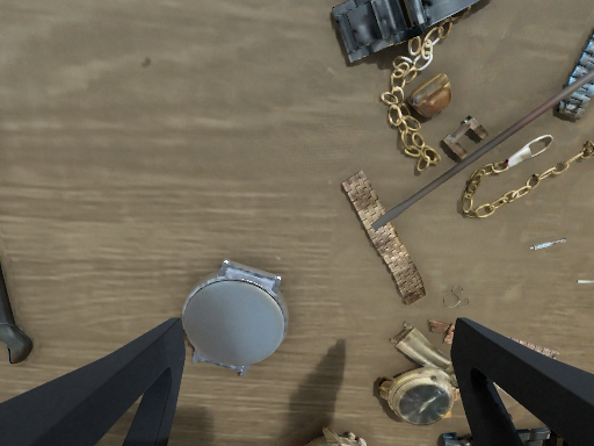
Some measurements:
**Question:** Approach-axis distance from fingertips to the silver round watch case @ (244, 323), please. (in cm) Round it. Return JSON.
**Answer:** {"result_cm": 6}

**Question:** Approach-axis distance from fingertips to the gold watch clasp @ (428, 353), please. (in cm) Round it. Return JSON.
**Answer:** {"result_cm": 6}

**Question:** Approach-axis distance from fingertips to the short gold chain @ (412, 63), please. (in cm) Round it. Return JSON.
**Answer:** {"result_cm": 6}

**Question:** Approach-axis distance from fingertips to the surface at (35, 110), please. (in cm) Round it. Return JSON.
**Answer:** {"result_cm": 7}

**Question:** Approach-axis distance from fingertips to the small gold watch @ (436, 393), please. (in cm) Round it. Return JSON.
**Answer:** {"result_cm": 5}

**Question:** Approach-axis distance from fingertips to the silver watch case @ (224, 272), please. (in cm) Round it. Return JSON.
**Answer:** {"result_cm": 6}

